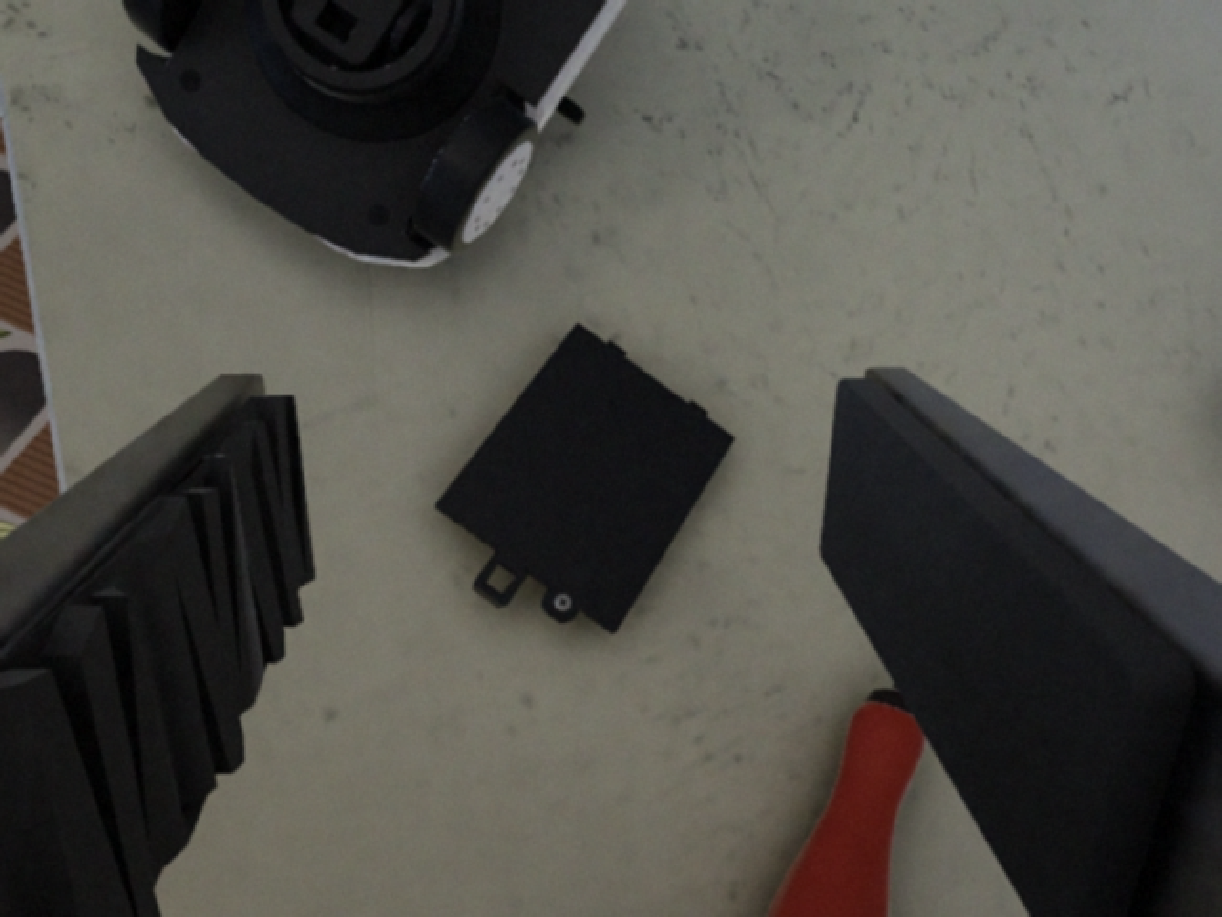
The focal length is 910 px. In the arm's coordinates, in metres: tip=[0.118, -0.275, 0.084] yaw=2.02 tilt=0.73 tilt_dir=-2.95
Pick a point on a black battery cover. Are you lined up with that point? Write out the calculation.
Black battery cover: at (617, 459)
Going straight down, the gripper lands at: (450, 622)
Offset right in the image ≈ 0.034 m
Offset up in the image ≈ 0.034 m
Image right, in the arm's axes = (cos(yaw), sin(yaw)) = (cos(2.02), sin(2.02)) = (-0.434, 0.901)
Image up, in the arm's axes = (-sin(yaw), cos(yaw)) = (-0.901, -0.434)
Move = offset right * image right + offset up * image up = 0.034 * (-0.434, 0.901) + 0.034 * (-0.901, -0.434) = (-0.045, 0.016) m
Goal = tip + move = (0.118, -0.275) + (-0.045, 0.016) = (0.073, -0.259) m
Length of the move = sqrt((-0.045)^2 + 0.016^2) = 0.048 m
Lined up (within 0.02 m)? 0.048 >= 0.02, so no
